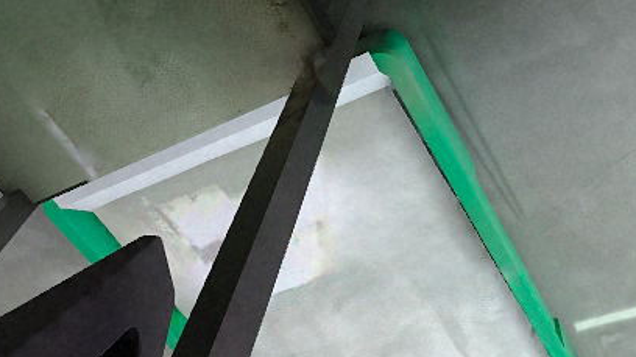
Along the camera's viewing axis, pixel (92, 228) is 72 cm out.
A straight line from pixel (119, 153) to pixel (622, 239) would be 46 cm long.
The 3D distance between pixel (92, 228) and pixel (278, 159) comes to 39 cm.
